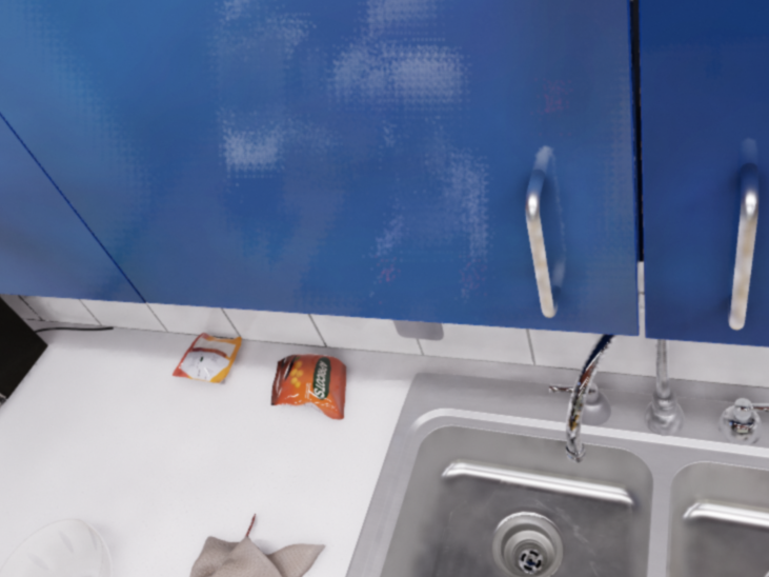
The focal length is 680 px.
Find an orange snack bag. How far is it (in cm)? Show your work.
Location: (302, 384)
Endpoints: (275, 376), (345, 390)
Size in pixels = sqrt((345 - 275)^2 + (390 - 376)^2) = 71 px
Real size ≈ 13.4 cm
Distance from the camera = focal length * real size / size in pixels = 680 * 13.4 / 71 = 128.3 cm
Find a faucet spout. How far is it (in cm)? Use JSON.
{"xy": [602, 347], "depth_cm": 76.7}
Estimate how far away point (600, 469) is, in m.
1.09
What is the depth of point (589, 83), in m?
0.35
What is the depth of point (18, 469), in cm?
137.7
